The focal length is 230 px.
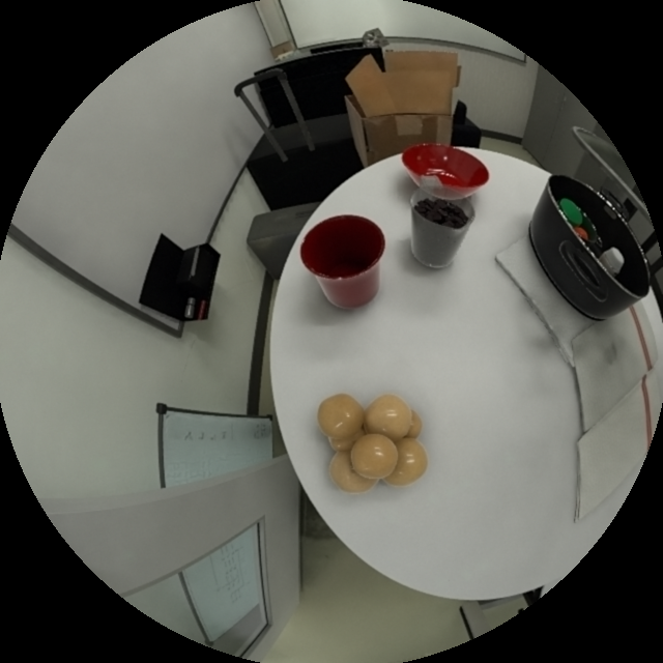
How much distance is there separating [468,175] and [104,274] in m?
0.781

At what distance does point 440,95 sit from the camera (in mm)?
362

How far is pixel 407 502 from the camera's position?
204 mm

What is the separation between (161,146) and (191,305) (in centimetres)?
51.3

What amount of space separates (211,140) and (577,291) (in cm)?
114.4

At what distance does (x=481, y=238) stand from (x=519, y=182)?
0.262 metres

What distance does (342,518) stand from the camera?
21.1 centimetres

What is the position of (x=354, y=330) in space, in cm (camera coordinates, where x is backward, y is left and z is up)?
(-28.8, -2.9, 0.1)

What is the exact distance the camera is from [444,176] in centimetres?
35.0

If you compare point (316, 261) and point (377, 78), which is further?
point (377, 78)

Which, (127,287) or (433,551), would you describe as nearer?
(433,551)

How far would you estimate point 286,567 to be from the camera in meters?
0.594

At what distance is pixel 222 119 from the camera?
24.79 inches

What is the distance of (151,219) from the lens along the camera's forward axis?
44.5 centimetres

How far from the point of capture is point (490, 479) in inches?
7.45

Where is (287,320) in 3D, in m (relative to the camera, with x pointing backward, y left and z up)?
(-0.312, 0.060, 0.015)

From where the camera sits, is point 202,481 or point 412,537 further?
point 202,481
